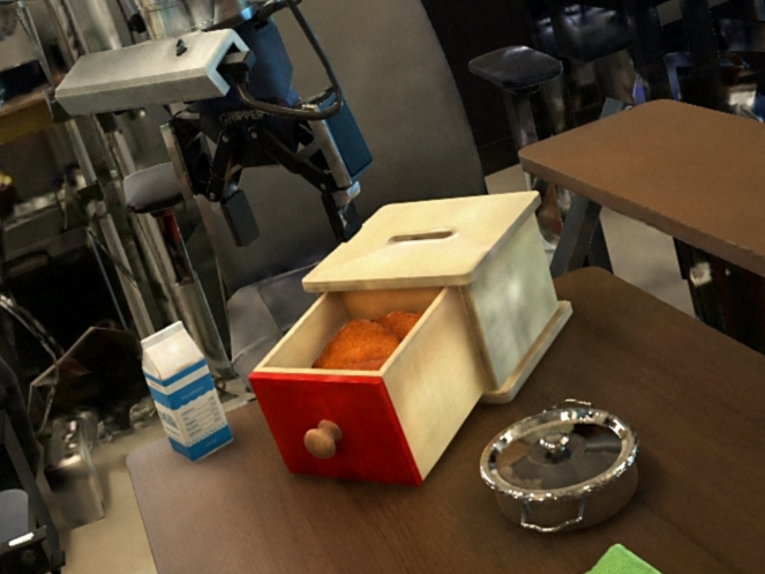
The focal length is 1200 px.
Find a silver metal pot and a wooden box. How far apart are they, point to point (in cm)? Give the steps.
Silver metal pot: pixel (597, 504), depth ≈ 71.6 cm
Wooden box: pixel (466, 241), depth ≈ 91.3 cm
Difference across the image ≈ 15.7 cm
Depth difference = 91.3 − 71.6 = 19.7 cm
Straight-line distance = √(difference across the image² + depth difference²) = √(15.7² + 19.7²) = 25.2 cm
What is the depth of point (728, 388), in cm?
82.0
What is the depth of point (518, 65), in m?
1.747
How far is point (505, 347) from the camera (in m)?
0.908
